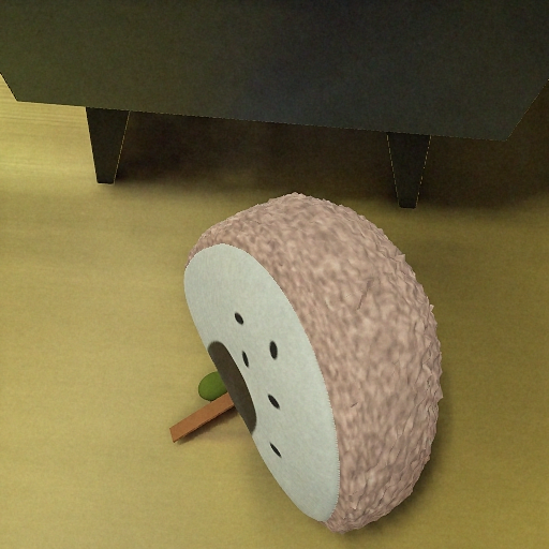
1. Checking: how far is the pink plush toy at 317,297 from my camera right now? (in millimetres)
290 millimetres
2. Please estimate how far the surface at 56,523 lies from the pink plush toy at 317,297. (in millimetres)
240 millimetres
3. Depth reading at the surface at 83,121? (in millimetres)
491 millimetres
4. How far away from the viewer does the surface at 543,75 sit? (in millimetres)
301 millimetres
5. How far is the surface at 56,523 from me, looking through this camera? (in millimetres)
367 millimetres
6. Is the camera closer to the surface at 88,358 than to the surface at 291,179? True or false?
true
7. At what distance from the camera does the surface at 529,406 appear? (in millimetres)
407 millimetres
8. What distance separates the surface at 44,188 from the camera? (in millimetres)
464 millimetres
